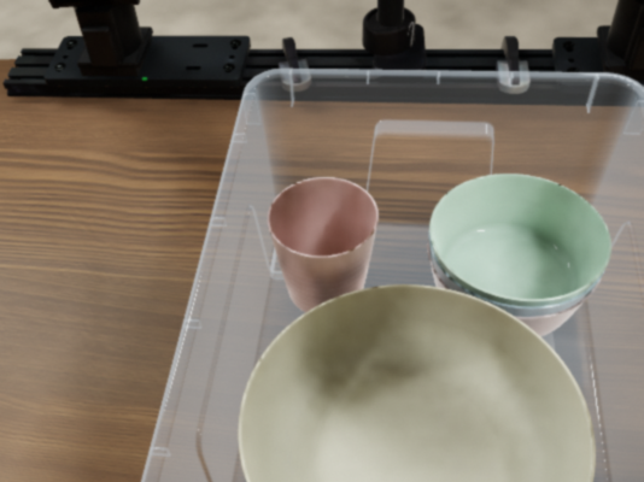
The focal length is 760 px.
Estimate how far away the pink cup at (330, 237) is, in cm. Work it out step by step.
Physical size ≈ 7.3 cm
Opposite edges: (276, 255), (377, 223)
Apparent size = sqrt((377 - 276)^2 + (255 - 223)^2) = 106 px
Depth = focal length * physical size / apparent size = 760 * 7.3 / 106 = 52.3 cm
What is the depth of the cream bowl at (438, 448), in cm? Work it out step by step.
Physical size ≈ 20.5 cm
Opposite edges: (238, 431), (593, 431)
Apparent size = 593 - 238 = 355 px
Depth = focal length * physical size / apparent size = 760 * 20.5 / 355 = 43.9 cm
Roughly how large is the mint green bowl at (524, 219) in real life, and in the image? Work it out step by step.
Physical size ≈ 11.9 cm
Opposite edges: (430, 239), (611, 239)
Apparent size = 611 - 430 = 181 px
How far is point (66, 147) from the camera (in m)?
0.741
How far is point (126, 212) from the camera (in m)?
0.678
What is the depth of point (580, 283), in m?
0.534
